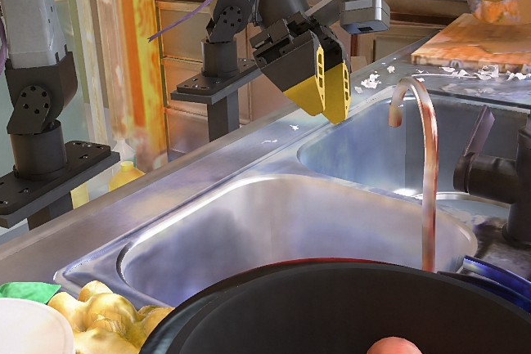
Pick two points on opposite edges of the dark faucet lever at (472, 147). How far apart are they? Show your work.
Physical size ~ 9.1 cm
Edges: (457, 190), (488, 107)
Apparent size = sqrt((488 - 457)**2 + (190 - 107)**2) = 89 px
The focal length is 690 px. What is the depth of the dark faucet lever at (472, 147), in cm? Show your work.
Distance from the camera = focal length * physical size / apparent size = 690 * 9.1 / 89 = 70.6 cm
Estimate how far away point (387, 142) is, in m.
1.121
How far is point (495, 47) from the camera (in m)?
1.287
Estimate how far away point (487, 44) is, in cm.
130.6
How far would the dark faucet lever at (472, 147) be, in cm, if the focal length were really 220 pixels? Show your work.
Distance from the camera = focal length * physical size / apparent size = 220 * 9.1 / 89 = 22.5 cm
